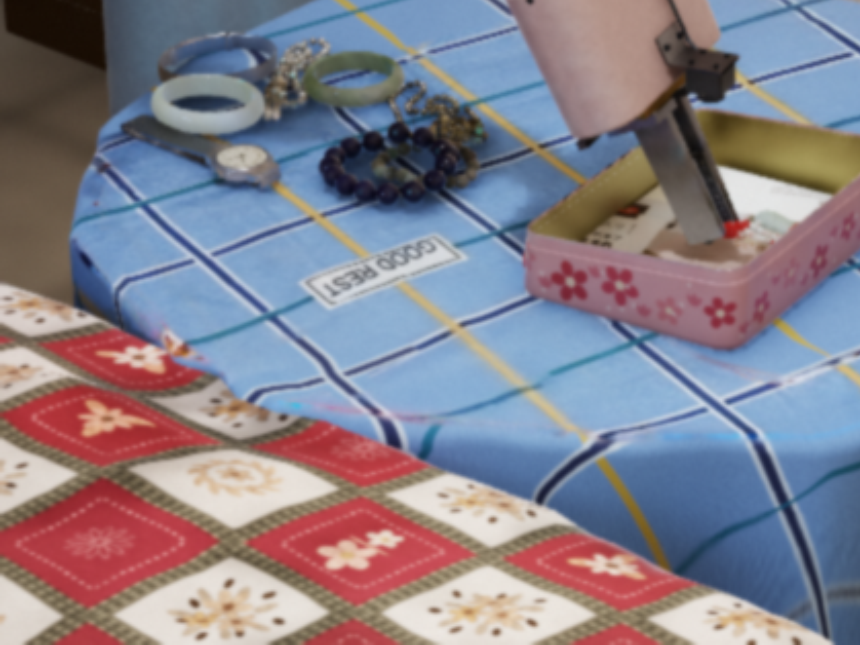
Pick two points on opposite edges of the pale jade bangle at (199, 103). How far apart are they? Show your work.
Physical size ≈ 7.2 cm
Edges: (151, 103), (264, 103)
Apparent size = 264 - 151 = 113 px
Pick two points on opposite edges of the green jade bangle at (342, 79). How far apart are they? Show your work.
Physical size ≈ 6.6 cm
Edges: (302, 79), (404, 79)
Apparent size = 404 - 302 = 102 px
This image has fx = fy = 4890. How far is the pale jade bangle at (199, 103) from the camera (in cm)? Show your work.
Distance = focal length * physical size / apparent size = 4890 * 7.2 / 113 = 311.6 cm
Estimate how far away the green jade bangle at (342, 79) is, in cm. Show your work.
Distance = focal length * physical size / apparent size = 4890 * 6.6 / 102 = 316.4 cm
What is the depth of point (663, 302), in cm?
286.7
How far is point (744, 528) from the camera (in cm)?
280.6
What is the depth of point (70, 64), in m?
4.589
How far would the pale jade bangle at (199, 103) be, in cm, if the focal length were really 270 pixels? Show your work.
Distance = focal length * physical size / apparent size = 270 * 7.2 / 113 = 17.2 cm
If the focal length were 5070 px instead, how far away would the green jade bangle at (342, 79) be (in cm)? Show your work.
Distance = focal length * physical size / apparent size = 5070 * 6.6 / 102 = 328.1 cm
